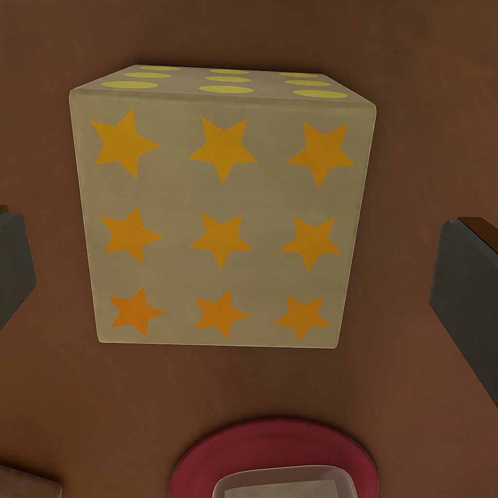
Query: what sideways move puts the gripper in line with the puzzle cube? Use metres. Format: JSON Positive means left.
Result: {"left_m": -0.006}
Query: The spot at pixel (388, 464) right of the gripper? Format: JSON
Result: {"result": true}
Query: How far to the left or right of where the gripper is pointing is the spot at pixel (136, 426)? Use metres. Format: JSON Count left as positive.
Result: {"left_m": 0.042}
Query: Along the gripper's forward direction, how far do the fingertips have left to the spot at pixel (136, 426)? Use metres. Format: JSON
Result: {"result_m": 0.062}
Query: How far does the hand need to go straight ahead to be even with the spot at pixel (388, 464)? Use metres. Format: JSON
Result: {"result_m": 0.064}
Query: remaining fingertip advance to the spot at pixel (326, 351)? Use metres. Format: JSON
Result: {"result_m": 0.063}
Query: Give the lateral move that would center the gripper on the spot at pixel (326, 351). Use metres. Format: JSON Use signs: + is left.
Result: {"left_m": -0.032}
